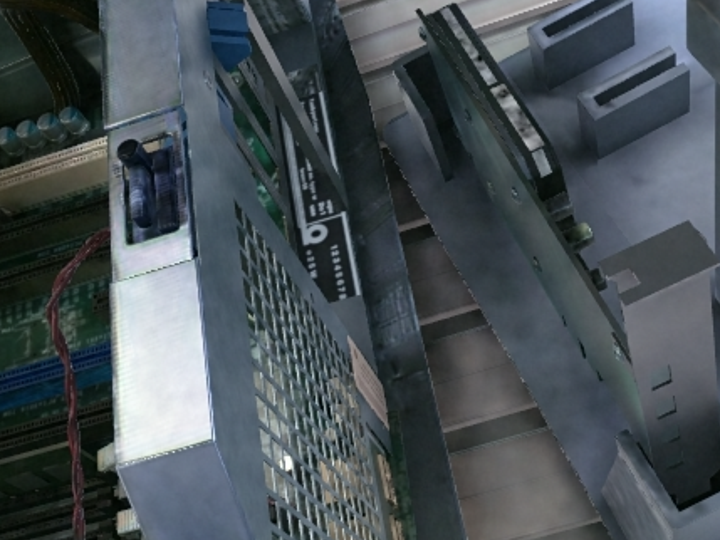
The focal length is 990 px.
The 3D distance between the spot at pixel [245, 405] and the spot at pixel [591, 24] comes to 9.0 inches.
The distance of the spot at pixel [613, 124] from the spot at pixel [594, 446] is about 4.2 inches.
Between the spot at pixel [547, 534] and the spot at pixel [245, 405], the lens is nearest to the spot at pixel [245, 405].
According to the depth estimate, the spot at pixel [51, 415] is 12.6 inches from the camera.
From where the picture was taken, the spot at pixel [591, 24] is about 13.5 inches away.
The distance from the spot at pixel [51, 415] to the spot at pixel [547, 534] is 6.3 inches.
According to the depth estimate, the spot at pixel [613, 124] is 13.0 inches from the camera.
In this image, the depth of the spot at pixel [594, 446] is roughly 11.7 inches.
